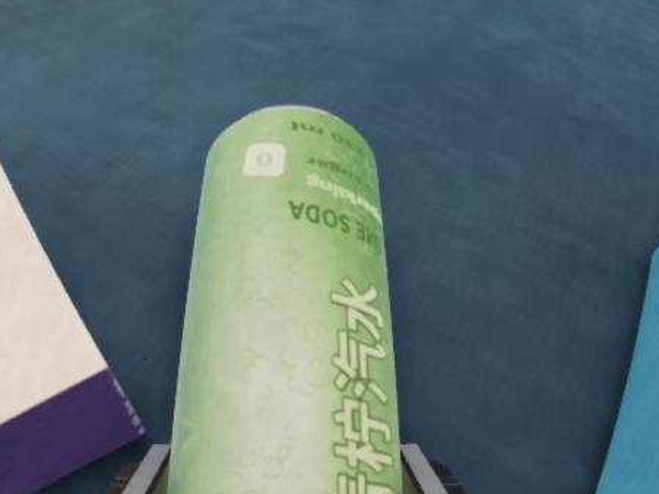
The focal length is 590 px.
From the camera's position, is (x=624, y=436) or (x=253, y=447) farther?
(x=624, y=436)

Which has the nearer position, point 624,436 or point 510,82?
point 624,436

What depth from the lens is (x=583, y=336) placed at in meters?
0.198

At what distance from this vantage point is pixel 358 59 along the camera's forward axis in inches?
11.27

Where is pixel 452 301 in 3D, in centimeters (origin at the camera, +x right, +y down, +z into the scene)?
(4.3, 1.9, 20.2)

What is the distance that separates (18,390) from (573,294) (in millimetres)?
188

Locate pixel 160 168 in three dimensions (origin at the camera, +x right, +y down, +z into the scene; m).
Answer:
(-0.068, -0.033, 0.230)

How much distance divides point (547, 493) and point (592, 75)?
0.240 meters

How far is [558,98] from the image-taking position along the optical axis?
0.934 ft

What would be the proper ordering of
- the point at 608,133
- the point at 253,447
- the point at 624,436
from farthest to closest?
the point at 608,133, the point at 624,436, the point at 253,447

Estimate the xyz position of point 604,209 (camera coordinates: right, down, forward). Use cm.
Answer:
(12.0, -1.9, 23.9)

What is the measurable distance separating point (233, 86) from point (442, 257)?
12.7 centimetres

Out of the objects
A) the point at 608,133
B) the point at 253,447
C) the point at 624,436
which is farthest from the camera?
the point at 608,133

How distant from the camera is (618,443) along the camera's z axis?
0.164m

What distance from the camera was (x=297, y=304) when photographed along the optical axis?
0.130 m

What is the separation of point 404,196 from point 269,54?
11.0 centimetres

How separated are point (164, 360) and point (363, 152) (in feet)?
0.296

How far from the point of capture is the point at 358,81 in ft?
0.901

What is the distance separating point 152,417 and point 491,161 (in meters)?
0.173

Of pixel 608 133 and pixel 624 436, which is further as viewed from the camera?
pixel 608 133

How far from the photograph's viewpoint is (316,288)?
13.4cm

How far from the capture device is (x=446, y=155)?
0.247 m

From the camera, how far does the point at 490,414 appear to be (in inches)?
6.98
